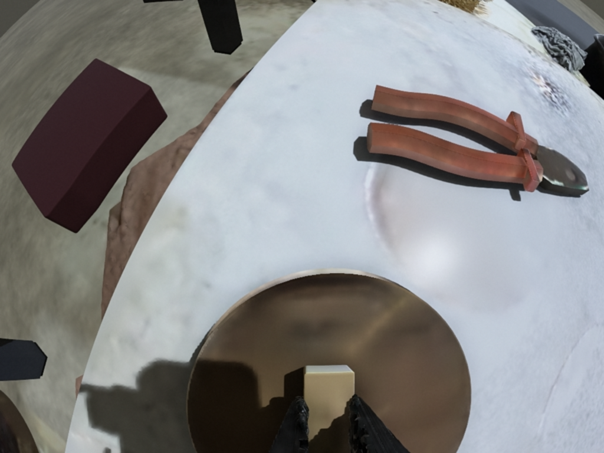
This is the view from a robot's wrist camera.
The along-axis distance from the fingertips to the red handled pliers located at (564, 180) works out to 3.0 inches.
The in-plane displacement between the gripper axis and the red handled pliers amounts to 7.0 inches right and 2.9 inches up.
